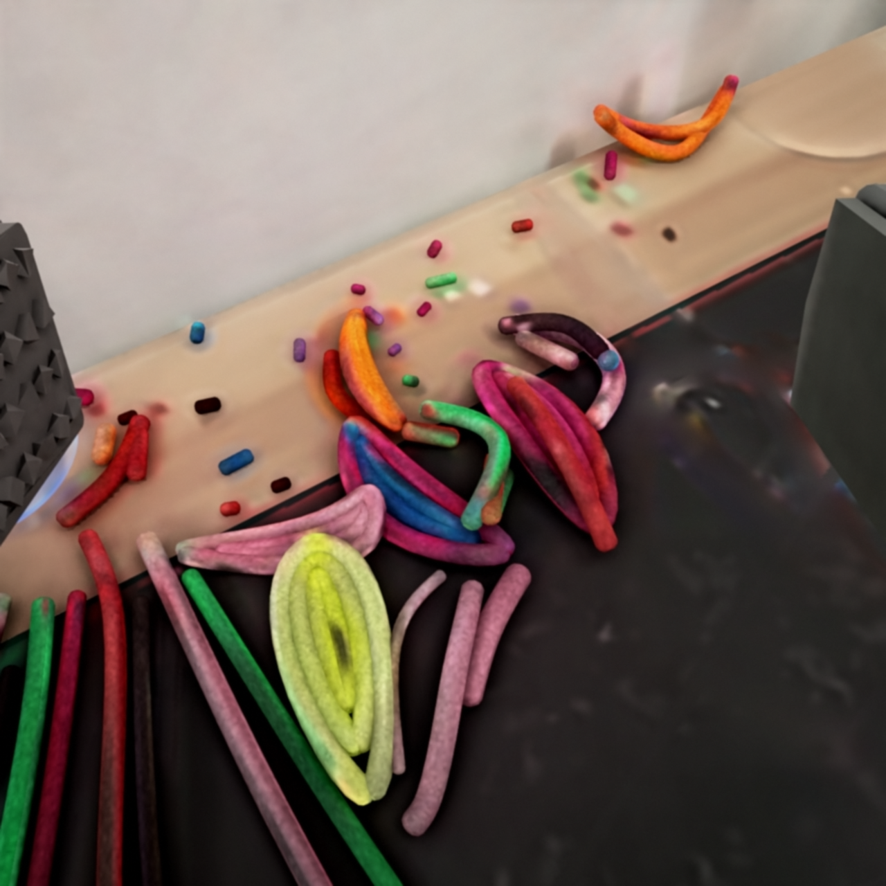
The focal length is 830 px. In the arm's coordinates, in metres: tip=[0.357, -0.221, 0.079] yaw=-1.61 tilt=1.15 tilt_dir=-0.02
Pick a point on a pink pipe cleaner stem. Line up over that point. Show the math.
Pink pipe cleaner stem: pixel (431, 793)
Where the gripper would land: (487, 683)
Offset right in the picture: about -0.014 m
Offset up in the picture: about -0.027 m
Picture right, in the arm's axes = (cos(yaw), sin(yaw)) = (cos(-1.61), sin(-1.61)) = (-0.039, -0.999)
Picture up, in the arm's axes = (-sin(yaw), cos(yaw)) = (0.999, -0.039)
Move = offset right * picture right + offset up * picture up = -0.014 * (-0.039, -0.999) + (-0.027) * (0.999, -0.039) = (-0.026, 0.015) m
Goal = tip + move = (0.357, -0.221) + (-0.026, 0.015) = (0.331, -0.206) m
Distance to move = sqrt((-0.026)^2 + 0.015^2) = 0.030 m
Lined up to begin with (within 0.02 m)? 0.030 >= 0.02, so no
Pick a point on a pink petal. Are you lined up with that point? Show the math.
Pink petal: pixel (363, 519)
Where the gripper would land: (487, 683)
Offset right in the picture: about -0.032 m
Offset up in the picture: about 0.043 m
Picture right, in the arm's axes = (cos(yaw), sin(yaw)) = (cos(-1.61), sin(-1.61)) = (-0.039, -0.999)
Picture up, in the arm's axes = (-sin(yaw), cos(yaw)) = (0.999, -0.039)
Move = offset right * picture right + offset up * picture up = -0.032 * (-0.039, -0.999) + 0.043 * (0.999, -0.039) = (0.044, 0.030) m
Goal = tip + move = (0.357, -0.221) + (0.044, 0.030) = (0.401, -0.191) m
Distance to move = sqrt(0.044^2 + 0.030^2) = 0.053 m
Lined up (within 0.02 m)? 0.053 >= 0.02, so no
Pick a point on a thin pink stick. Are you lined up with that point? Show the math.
Thin pink stick: pixel (190, 639)
Where the gripper would land: (487, 683)
Offset right in the picture: about -0.076 m
Offset up in the picture: about 0.012 m
Picture right, in the arm's axes = (cos(yaw), sin(yaw)) = (cos(-1.61), sin(-1.61)) = (-0.039, -0.999)
Picture up, in the arm's axes = (-sin(yaw), cos(yaw)) = (0.999, -0.039)
Move = offset right * picture right + offset up * picture up = -0.076 * (-0.039, -0.999) + 0.012 * (0.999, -0.039) = (0.015, 0.075) m
Goal = tip + move = (0.357, -0.221) + (0.015, 0.075) = (0.372, -0.146) m
Distance to move = sqrt(0.015^2 + 0.075^2) = 0.076 m
Lined up (within 0.02 m)? 0.076 >= 0.02, so no
